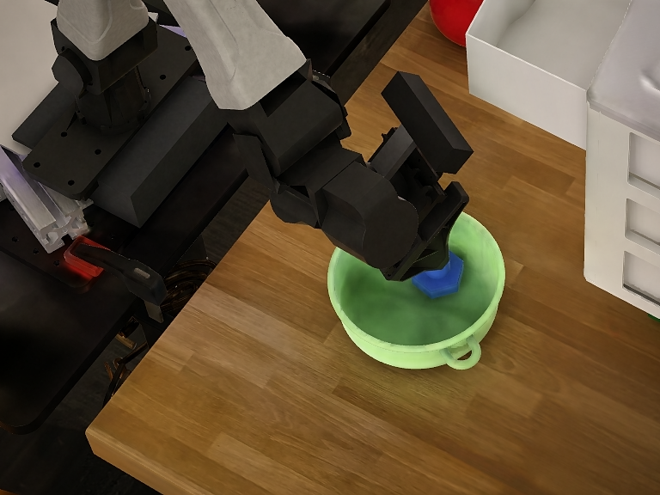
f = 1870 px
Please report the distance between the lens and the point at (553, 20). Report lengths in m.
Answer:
1.6
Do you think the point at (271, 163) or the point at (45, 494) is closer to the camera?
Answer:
point at (271, 163)
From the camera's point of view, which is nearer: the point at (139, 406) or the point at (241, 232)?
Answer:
point at (139, 406)
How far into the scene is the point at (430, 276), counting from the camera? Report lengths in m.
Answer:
1.7
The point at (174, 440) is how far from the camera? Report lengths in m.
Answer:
1.6
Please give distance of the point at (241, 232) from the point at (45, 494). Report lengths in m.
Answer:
0.5
